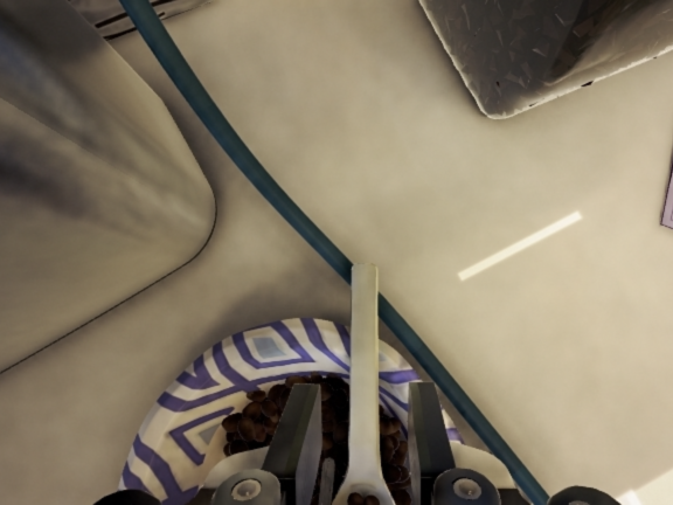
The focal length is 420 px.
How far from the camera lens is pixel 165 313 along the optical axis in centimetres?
23.2

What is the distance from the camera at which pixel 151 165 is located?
0.172 meters

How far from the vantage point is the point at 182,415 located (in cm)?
18.7

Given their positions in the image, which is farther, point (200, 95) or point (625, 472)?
point (625, 472)

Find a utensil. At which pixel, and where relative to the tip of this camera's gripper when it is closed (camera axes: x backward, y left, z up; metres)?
(325, 488), offset (-0.069, 0.013, -0.061)

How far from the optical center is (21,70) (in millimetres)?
114

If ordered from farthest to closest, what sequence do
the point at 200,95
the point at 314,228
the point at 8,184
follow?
the point at 314,228, the point at 200,95, the point at 8,184

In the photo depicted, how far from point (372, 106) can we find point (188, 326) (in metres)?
0.159

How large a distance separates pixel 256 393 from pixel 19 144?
0.461 feet

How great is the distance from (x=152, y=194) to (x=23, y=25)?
67 millimetres

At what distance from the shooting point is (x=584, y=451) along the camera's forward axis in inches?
7.63

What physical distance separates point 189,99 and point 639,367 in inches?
9.42

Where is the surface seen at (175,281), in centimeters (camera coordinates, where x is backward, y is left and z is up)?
(-23.4, 8.5, -1.5)

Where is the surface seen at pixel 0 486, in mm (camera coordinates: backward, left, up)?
(-224, 164, -116)

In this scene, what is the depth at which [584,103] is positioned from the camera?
22.7 centimetres

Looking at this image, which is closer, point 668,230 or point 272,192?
point 272,192

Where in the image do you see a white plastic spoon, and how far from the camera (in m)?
(365, 440), 0.177 m

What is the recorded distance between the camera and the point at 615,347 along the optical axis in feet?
0.659

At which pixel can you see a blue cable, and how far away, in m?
(172, 53), 0.144 m

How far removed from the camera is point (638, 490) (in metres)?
0.188
